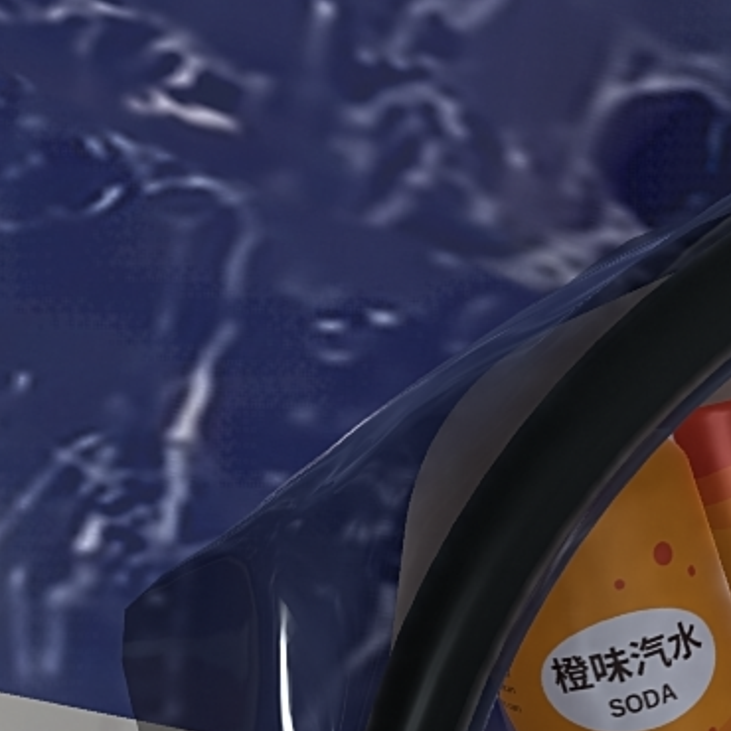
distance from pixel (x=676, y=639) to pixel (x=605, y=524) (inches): 1.3
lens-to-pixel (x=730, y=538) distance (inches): 11.8
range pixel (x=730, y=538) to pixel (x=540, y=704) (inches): 2.8
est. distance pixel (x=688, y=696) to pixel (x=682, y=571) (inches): 1.1
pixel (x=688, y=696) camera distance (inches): 10.4
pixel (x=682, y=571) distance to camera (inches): 10.5
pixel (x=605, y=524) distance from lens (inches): 10.3
